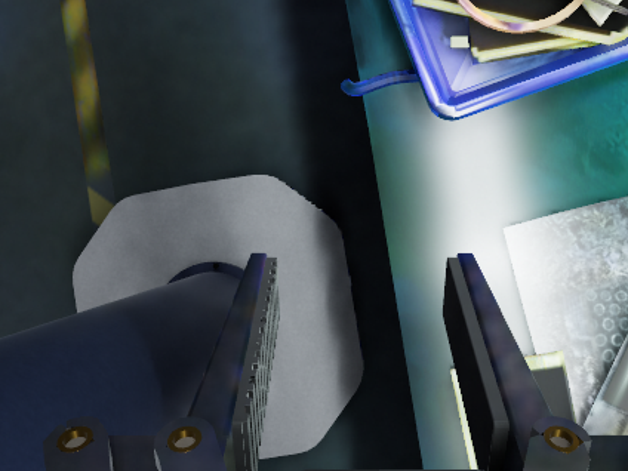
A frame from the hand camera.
What depth does the camera see the dark tweezers at 609,5 at in cm? Format: JSON

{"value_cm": 33}

What depth does the camera see the spot at pixel 70,356 at in cm? Format: JSON

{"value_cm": 56}

What depth does the camera see the spot at pixel 468,214 at in cm? Format: JSON

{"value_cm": 38}

What depth does the camera see the spot at pixel 296,274 at in cm? Format: JSON

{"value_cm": 112}

What depth does the camera see the spot at pixel 150,402 at in cm? Format: JSON

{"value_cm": 63}

